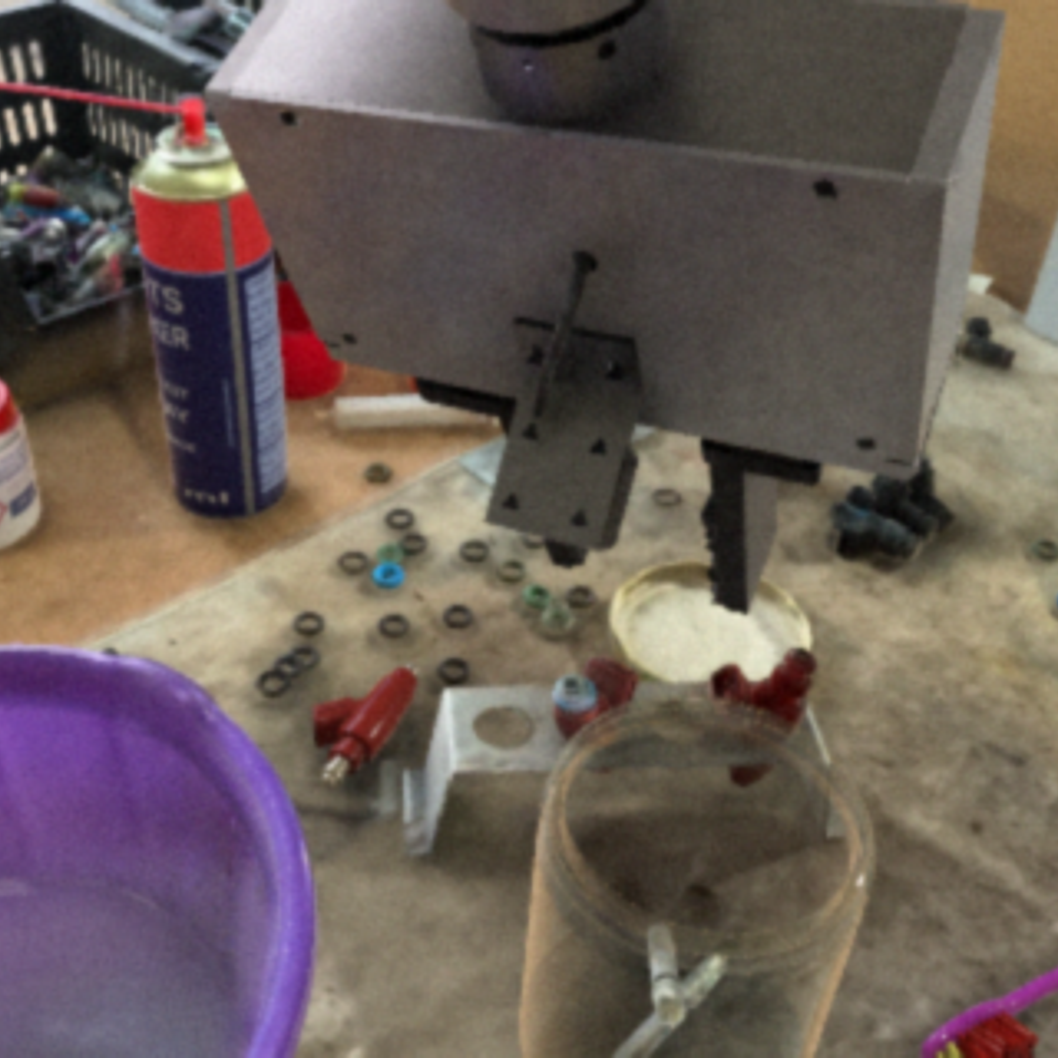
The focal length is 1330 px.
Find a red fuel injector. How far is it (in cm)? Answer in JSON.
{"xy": [368, 735], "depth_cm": 48.4}
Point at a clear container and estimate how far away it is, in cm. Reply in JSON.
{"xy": [692, 920], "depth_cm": 43.2}
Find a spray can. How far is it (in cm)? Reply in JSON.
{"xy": [216, 477], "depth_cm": 59.3}
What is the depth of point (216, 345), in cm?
55.1
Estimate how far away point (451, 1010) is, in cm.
41.6
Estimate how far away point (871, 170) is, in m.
0.213
